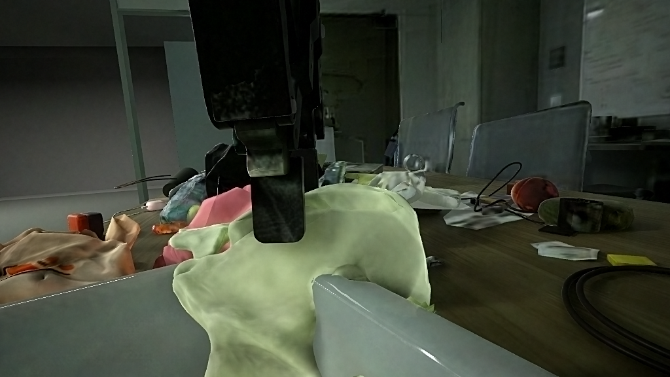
Measured from the camera, the closer of the surface at x=148, y=177 and the surface at x=530, y=277 is the surface at x=530, y=277.
Of the two, the black coiled cable at pixel x=631, y=353 and the surface at x=498, y=362, the one nearest the camera is the surface at x=498, y=362.
The 3D distance between the black coiled cable at pixel x=631, y=353 and the surface at x=178, y=273 comes to 29.9 cm.
The distance separating the surface at x=395, y=202 and the surface at x=498, y=362 is roughly 7.9 cm.
The distance from the camera to the surface at x=309, y=362 is 14.8 cm.
The distance of the surface at x=148, y=177 from the surface at x=309, y=362 is about 110.8 cm.
The estimated depth of the surface at x=178, y=273 from the camera is 15.9 cm.
Along the camera's viewing axis, the surface at x=395, y=202 is 15.0 cm out.
